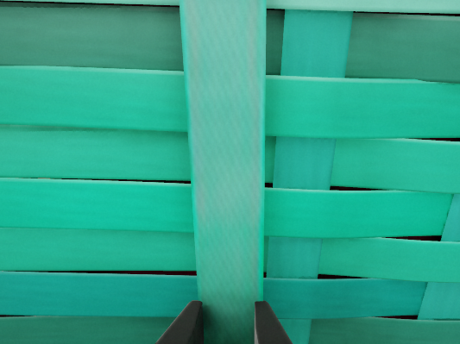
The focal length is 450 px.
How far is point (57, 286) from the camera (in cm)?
14.0
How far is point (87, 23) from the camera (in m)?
0.11
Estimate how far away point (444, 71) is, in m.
0.11
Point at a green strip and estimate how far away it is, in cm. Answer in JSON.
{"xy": [228, 306], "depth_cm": 11.0}
